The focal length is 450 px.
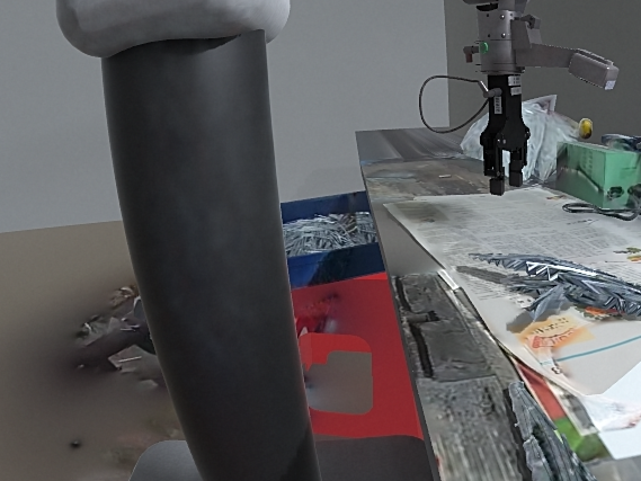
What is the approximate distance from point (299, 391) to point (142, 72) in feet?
0.95

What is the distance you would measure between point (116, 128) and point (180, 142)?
0.179 feet

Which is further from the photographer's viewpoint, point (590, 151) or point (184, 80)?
point (590, 151)

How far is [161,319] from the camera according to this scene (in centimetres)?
33.0

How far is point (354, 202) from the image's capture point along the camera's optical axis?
1.23 metres

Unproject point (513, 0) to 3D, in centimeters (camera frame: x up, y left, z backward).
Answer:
(27.8, -21.5, -43.8)

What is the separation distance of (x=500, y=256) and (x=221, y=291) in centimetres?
27.1

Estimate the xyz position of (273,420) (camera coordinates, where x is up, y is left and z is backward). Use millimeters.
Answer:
(-153, 43, -367)

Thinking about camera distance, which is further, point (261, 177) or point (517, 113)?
point (517, 113)

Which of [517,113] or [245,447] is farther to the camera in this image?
[517,113]

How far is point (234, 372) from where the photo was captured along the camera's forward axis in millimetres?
339

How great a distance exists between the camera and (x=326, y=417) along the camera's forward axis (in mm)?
989

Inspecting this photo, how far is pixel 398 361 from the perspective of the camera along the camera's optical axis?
90.6 cm

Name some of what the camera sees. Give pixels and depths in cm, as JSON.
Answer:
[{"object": "black power cord", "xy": [612, 212], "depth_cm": 54.6}, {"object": "green power box", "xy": [616, 169], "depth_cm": 58.9}]

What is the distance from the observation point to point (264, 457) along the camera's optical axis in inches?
14.63

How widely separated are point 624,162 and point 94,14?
702mm

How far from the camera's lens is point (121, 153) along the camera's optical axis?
0.29 meters

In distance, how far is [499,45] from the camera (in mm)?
469
